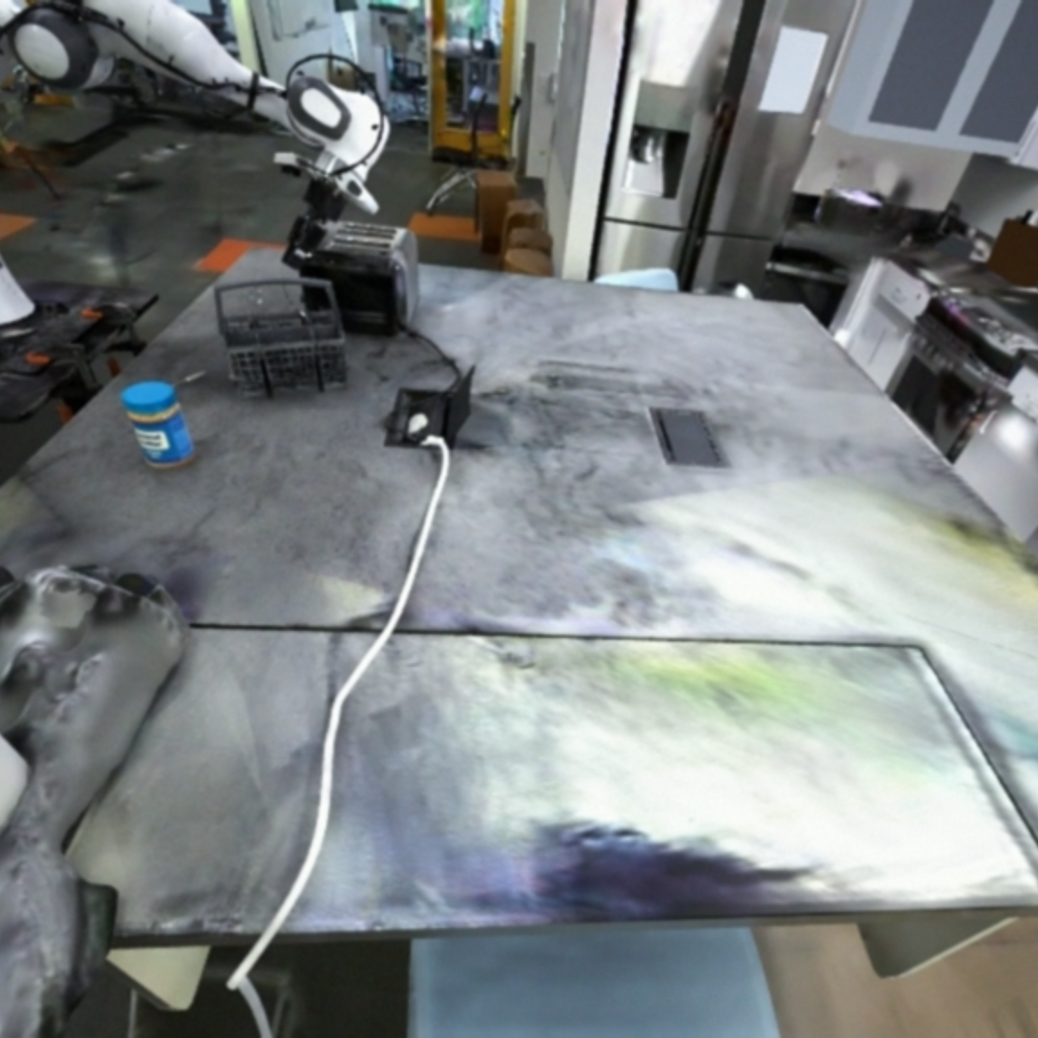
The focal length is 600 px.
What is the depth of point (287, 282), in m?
1.16
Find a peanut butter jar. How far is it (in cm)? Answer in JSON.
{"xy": [161, 438], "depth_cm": 99.1}
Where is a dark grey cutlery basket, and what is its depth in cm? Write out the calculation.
Position in the image: (314, 343)
Edges: (275, 277), (290, 396)
Size in pixels = √((290 − 275)² + (396 − 277)²) = 120 px
Physical size ≈ 22.7 cm
Distance from the camera = focal length × physical size ÷ size in pixels = 600 × 22.7 ÷ 120 = 113.5 cm
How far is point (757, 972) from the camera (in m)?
0.87
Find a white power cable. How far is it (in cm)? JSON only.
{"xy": [316, 844], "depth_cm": 60.6}
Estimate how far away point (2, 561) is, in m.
0.85
